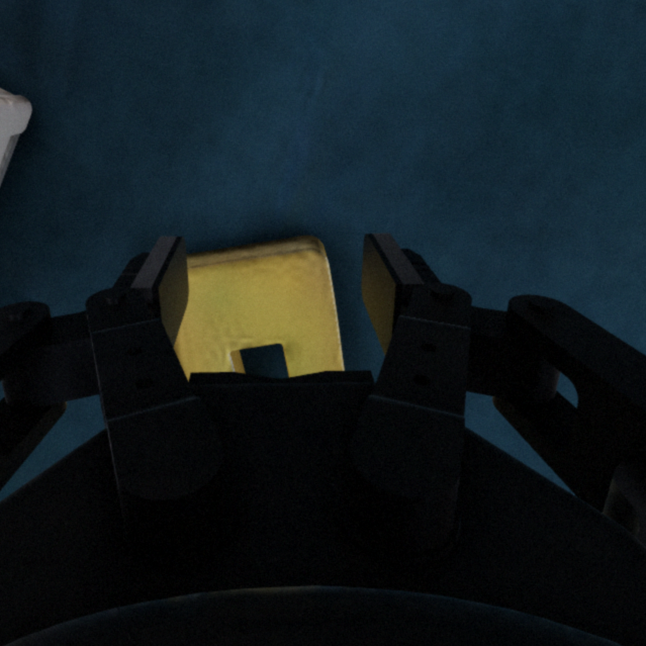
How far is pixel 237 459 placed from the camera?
2.84 inches

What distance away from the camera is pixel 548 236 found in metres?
0.239

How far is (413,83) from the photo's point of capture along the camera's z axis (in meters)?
0.205

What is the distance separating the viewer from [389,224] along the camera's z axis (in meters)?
0.230

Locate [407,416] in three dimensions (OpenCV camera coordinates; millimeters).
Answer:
(10, 10, 69)

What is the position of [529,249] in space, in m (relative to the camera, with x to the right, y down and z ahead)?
(0.090, -0.037, 0.241)

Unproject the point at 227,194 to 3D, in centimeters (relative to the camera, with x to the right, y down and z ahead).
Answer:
(-4.3, -5.9, 21.7)

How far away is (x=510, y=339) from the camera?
0.110m

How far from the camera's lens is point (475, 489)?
7.1 cm

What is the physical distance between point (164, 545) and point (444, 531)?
0.030 meters

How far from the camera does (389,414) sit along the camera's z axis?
0.068 metres

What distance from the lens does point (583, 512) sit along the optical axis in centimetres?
7.0

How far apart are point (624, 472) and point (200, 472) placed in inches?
2.43

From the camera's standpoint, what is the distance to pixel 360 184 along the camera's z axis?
22.1 cm
